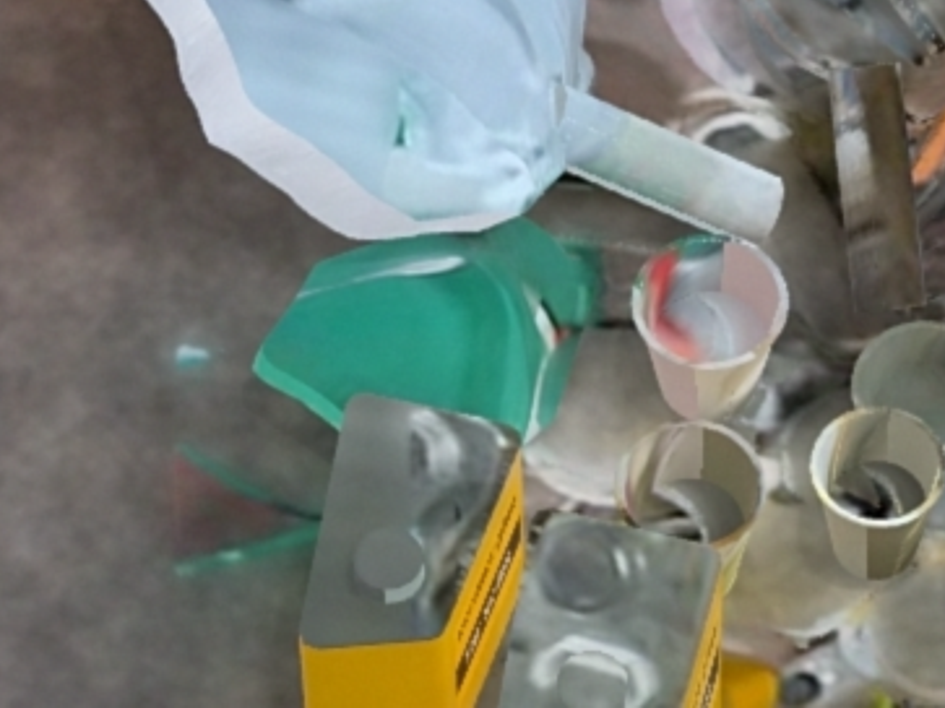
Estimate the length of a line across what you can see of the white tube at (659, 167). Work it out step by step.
Physical size ≈ 4.5 cm
Edge pixels: (644, 202), (674, 133)
Size in pixels = √((674 − 644)² + (202 − 133)²) = 75 px
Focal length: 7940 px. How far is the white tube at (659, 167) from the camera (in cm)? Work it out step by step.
Distance from the camera = focal length × physical size ÷ size in pixels = 7940 × 4.5 ÷ 75 = 476.4 cm
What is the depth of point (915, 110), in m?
4.825
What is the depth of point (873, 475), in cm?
466.3
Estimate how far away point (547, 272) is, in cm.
475.4
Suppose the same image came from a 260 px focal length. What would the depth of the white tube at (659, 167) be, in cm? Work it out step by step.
Distance from the camera = focal length × physical size ÷ size in pixels = 260 × 4.5 ÷ 75 = 15.6 cm
